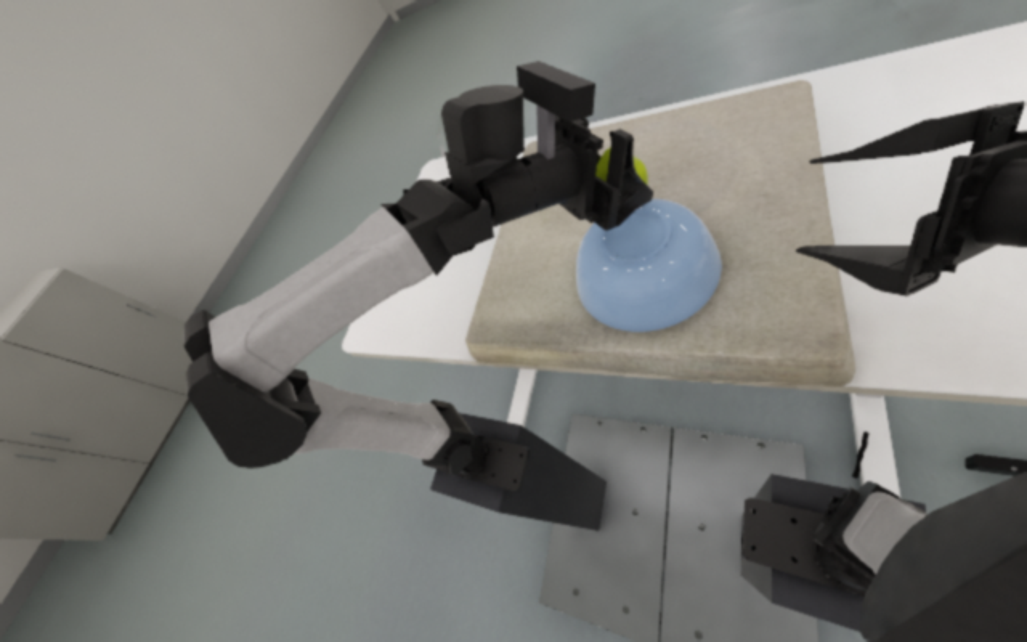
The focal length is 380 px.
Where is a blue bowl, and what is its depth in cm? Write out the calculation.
Location: (669, 280)
Edges: (579, 297), (713, 241)
Size in the image = √((713 − 579)² + (297 − 241)²) = 145 px
True size ≈ 18.5 cm
Distance = focal length × true size ÷ size in the image = 380 × 18.5 ÷ 145 = 48.5 cm
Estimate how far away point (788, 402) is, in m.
1.105
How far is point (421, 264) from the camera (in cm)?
34.9
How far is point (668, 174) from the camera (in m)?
0.631
